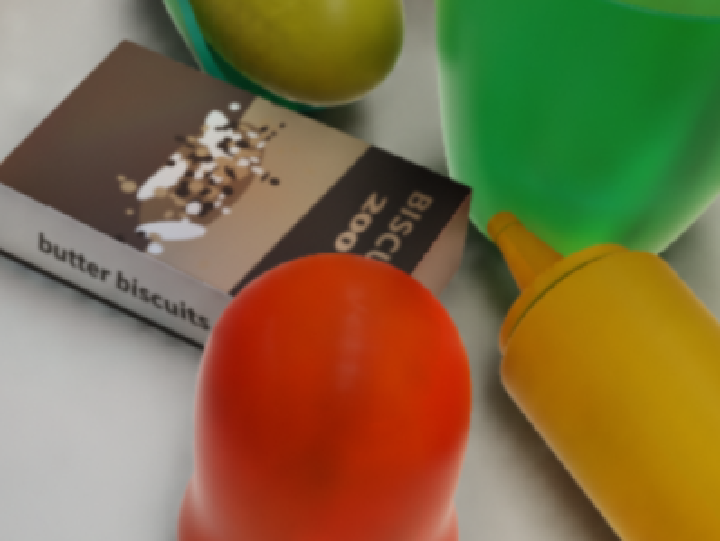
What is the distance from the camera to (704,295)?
333mm

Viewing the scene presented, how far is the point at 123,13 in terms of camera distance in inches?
14.63

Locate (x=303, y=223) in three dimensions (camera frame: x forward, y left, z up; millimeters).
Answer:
(310, 10, 8)

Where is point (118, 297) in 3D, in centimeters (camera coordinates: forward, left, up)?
(31.5, 4.3, -0.5)

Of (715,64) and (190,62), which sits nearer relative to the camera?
(715,64)

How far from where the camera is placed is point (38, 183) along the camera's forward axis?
0.31 m

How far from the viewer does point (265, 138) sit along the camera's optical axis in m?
0.32

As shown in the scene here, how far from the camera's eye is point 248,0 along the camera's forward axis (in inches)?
12.88

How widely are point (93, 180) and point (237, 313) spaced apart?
74 millimetres

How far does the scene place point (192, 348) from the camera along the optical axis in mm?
316

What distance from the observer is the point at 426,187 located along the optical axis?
12.54 inches

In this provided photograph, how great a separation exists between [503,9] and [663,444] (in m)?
0.07

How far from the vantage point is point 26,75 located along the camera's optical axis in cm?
35.7

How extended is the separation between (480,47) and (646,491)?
0.08 metres

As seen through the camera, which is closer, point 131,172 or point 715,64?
point 715,64

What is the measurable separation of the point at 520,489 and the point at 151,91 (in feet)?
0.33

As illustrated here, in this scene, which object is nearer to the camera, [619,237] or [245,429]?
[245,429]
